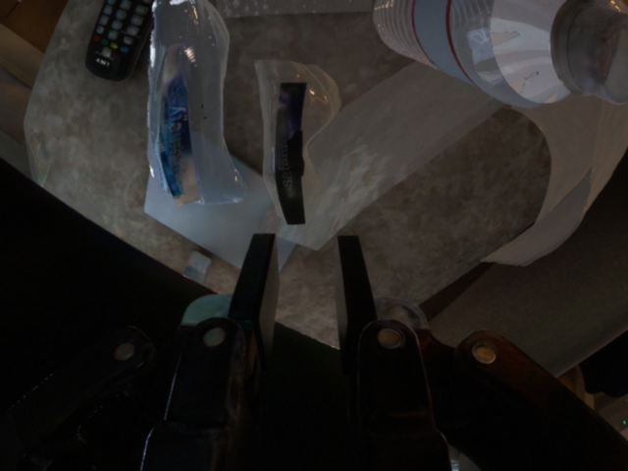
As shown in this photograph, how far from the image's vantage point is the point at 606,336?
268 mm

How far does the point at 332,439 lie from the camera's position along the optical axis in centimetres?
20.2

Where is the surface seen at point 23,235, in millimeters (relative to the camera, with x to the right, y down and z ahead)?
(-177, 0, 132)

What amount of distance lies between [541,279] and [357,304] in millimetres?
345

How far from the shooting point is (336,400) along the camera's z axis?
9.28 inches

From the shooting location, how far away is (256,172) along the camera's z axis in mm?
275

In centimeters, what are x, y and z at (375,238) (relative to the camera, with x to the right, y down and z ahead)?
(6.7, 0.4, 33.6)

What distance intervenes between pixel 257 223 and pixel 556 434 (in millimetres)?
295

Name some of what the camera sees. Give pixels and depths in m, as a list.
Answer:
- clear plastic bag (181, 60): 0.160 m

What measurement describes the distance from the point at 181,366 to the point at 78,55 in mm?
294

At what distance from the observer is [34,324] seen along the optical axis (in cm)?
11.2

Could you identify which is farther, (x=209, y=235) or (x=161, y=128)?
(x=209, y=235)

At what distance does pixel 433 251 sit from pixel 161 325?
29.9 centimetres

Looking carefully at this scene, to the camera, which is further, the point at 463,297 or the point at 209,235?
the point at 463,297

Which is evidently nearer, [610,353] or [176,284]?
[176,284]

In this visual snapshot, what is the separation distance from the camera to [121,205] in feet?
0.954

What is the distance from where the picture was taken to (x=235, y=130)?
0.252m

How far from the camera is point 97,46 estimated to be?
0.167m
